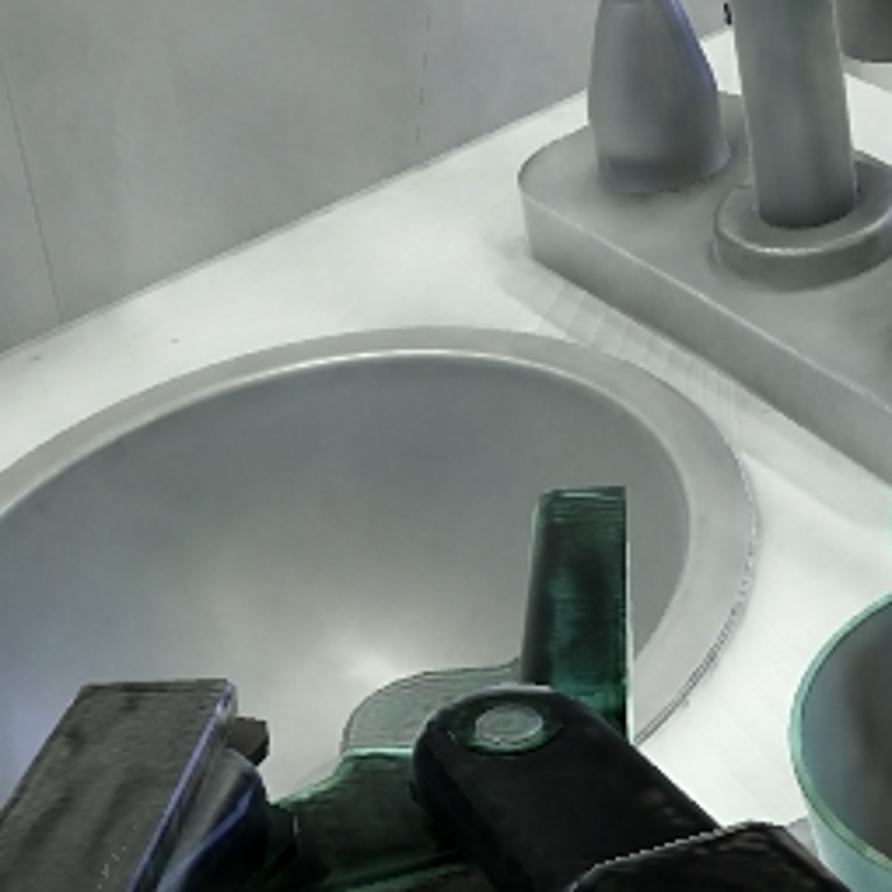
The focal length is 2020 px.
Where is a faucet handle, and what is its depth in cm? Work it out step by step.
Location: (666, 92)
Endpoints: (587, 99), (717, 81)
Size in the image = sqrt((717 - 587)^2 + (99 - 81)^2) = 131 px
True size: about 2.7 cm
Depth = focal length * true size / size in the image = 2020 * 2.7 / 131 = 41.6 cm
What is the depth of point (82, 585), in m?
0.41
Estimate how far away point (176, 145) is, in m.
0.45
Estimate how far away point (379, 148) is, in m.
0.48
